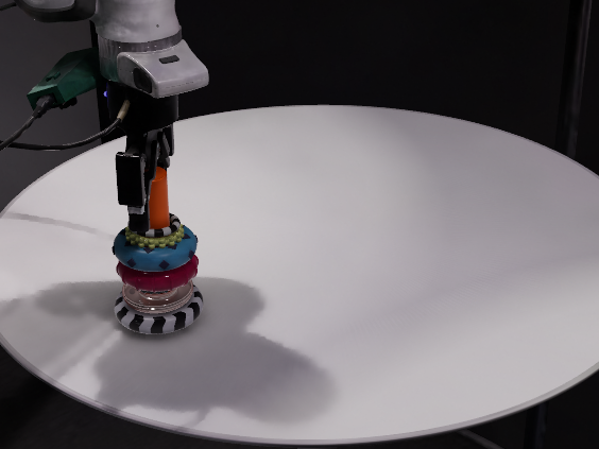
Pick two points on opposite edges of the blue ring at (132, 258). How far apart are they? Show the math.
Actual size ~ 9.6 cm
Edge pixels: (112, 251), (196, 247)
Size in pixels = sqrt((196 - 112)**2 + (251 - 247)**2) = 84 px
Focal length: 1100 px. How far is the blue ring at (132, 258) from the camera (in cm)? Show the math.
Distance from the camera = focal length * actual size / size in pixels = 1100 * 9.6 / 84 = 125.7 cm
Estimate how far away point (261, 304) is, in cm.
135.3
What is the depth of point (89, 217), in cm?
156.3
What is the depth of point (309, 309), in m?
1.342
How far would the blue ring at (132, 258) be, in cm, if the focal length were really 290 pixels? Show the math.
Distance from the camera = focal length * actual size / size in pixels = 290 * 9.6 / 84 = 33.1 cm
